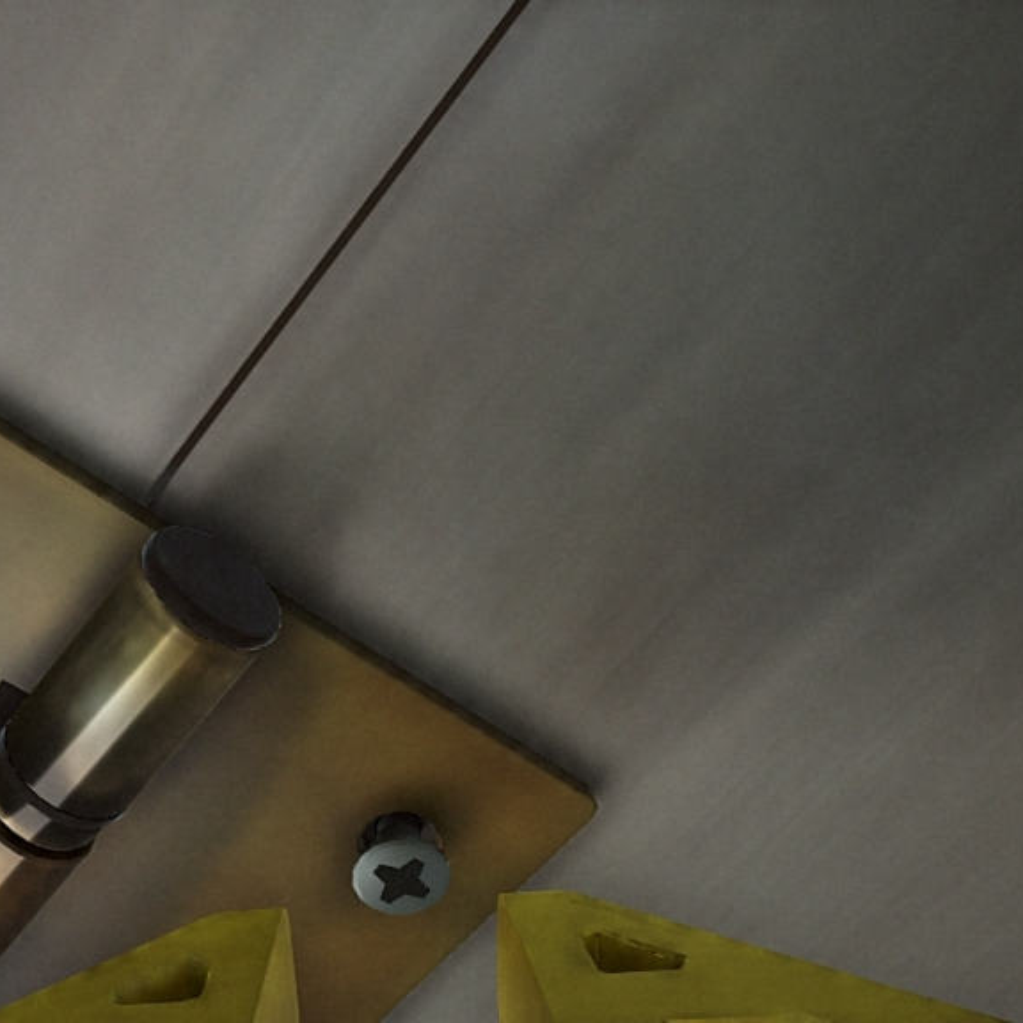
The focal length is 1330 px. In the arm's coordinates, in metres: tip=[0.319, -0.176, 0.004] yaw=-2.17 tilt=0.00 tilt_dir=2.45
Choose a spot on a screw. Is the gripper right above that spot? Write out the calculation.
Screw: pixel (395, 883)
Where the gripper would land: (389, 860)
Gap right in the image ≈ 0.000 m
Gap up in the image ≈ -0.002 m
Image right, in the arm's axes = (cos(yaw), sin(yaw)) = (cos(-2.17), sin(-2.17)) = (-0.564, -0.826)
Image up, in the arm's axes = (-sin(yaw), cos(yaw)) = (0.826, -0.564)
Move = gap right * image right + gap up * image up = 0.000 * (-0.564, -0.826) + (-0.002) * (0.826, -0.564) = (-0.002, 0.001) m
Target = tip + move = (0.319, -0.176) + (-0.002, 0.001) = (0.317, -0.175) m
Length of the move = sqrt((-0.002)^2 + 0.001^2) = 0.002 m
Lined up (within 0.02 m)? 0.002 < 0.02, so yes
